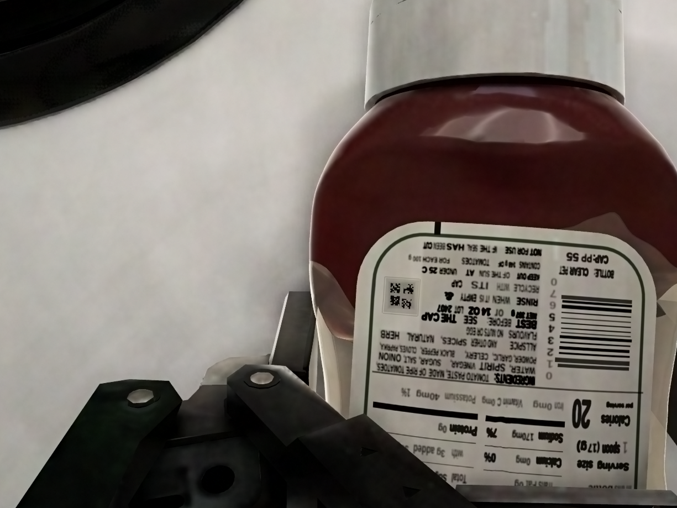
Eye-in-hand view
distance from camera to the spot at (635, 272)?
Answer: 0.13 m
What distance separates the spot at (476, 389) from the camera?
Answer: 0.13 m
Depth to the spot at (636, 180), please.
Answer: 0.13 m
Let me know the depth of the spot at (544, 351).
Answer: 0.13 m
